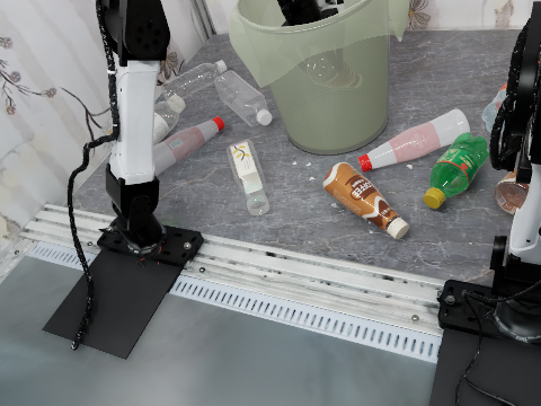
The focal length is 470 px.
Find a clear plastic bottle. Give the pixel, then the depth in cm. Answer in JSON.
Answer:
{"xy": [224, 84], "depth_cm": 107.7}

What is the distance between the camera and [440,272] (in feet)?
2.273

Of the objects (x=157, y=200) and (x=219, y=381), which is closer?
(x=219, y=381)

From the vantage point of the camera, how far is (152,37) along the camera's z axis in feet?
2.083

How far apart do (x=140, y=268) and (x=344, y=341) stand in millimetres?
383

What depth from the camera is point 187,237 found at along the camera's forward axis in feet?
2.747

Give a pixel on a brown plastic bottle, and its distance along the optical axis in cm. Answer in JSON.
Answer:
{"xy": [358, 197], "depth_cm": 76.3}

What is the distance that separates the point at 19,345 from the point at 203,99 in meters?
0.674

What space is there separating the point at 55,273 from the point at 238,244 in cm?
34.7

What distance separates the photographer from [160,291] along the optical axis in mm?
785

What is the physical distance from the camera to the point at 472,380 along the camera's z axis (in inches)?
22.37

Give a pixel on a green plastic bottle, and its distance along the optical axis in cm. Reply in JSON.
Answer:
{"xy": [467, 153], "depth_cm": 75.7}

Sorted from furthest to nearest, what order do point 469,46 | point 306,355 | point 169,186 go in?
point 469,46 > point 169,186 > point 306,355

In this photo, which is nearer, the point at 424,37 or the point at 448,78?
the point at 448,78

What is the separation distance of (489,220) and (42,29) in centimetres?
93.2

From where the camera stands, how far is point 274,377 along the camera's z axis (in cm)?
63.9

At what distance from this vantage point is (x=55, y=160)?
3.436 ft

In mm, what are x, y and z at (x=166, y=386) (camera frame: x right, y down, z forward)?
(-147, 258, 669)

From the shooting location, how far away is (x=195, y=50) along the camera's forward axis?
142.5cm

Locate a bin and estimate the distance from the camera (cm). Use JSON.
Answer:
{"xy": [315, 103], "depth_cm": 82.3}

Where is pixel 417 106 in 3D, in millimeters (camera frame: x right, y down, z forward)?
(302, -197, 961)
